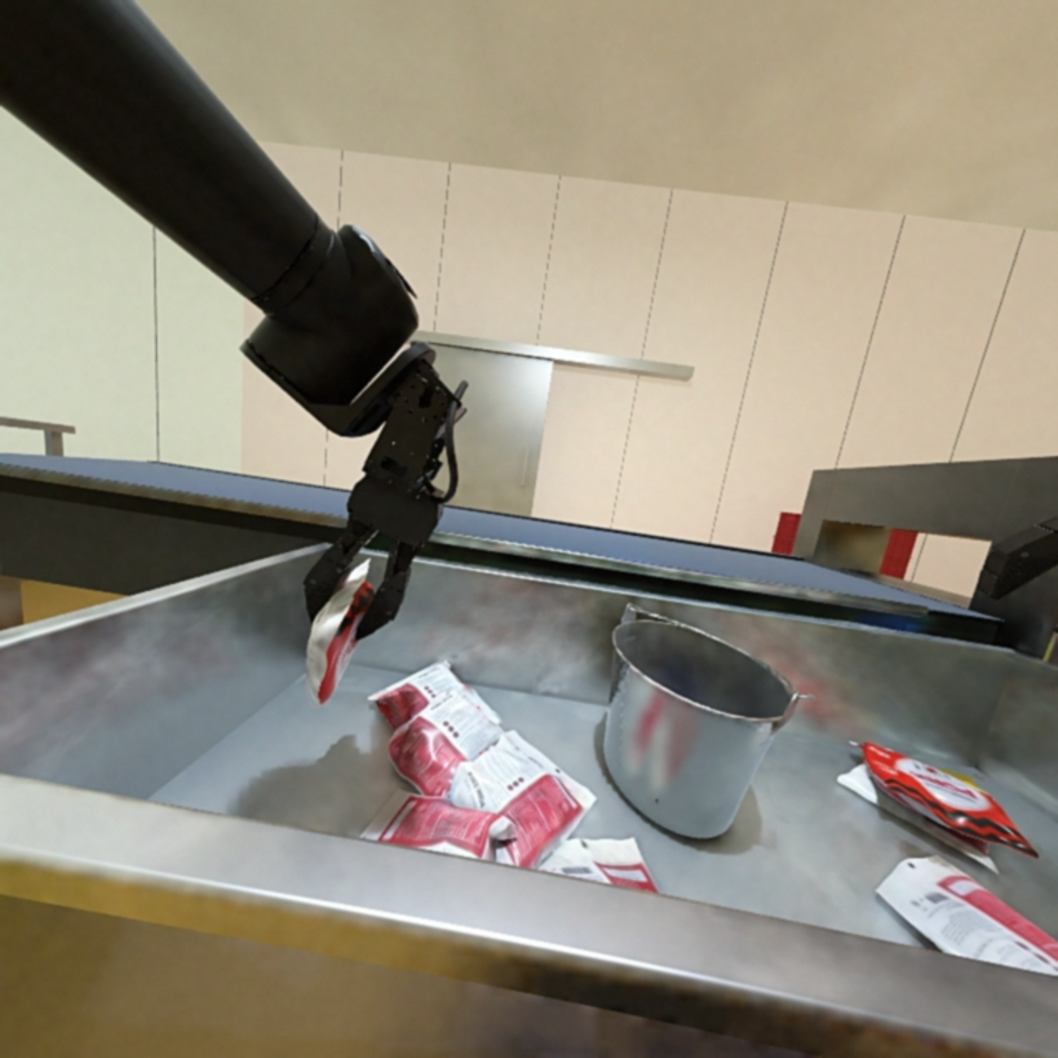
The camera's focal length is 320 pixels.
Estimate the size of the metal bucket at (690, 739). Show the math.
Real size ≈ 27.3 cm
Edges: (625, 796), (727, 643)
Apparent size = √((727 − 625)² + (796 − 643)²) = 184 px
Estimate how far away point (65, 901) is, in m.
0.126
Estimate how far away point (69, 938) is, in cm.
14.6
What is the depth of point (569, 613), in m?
0.596
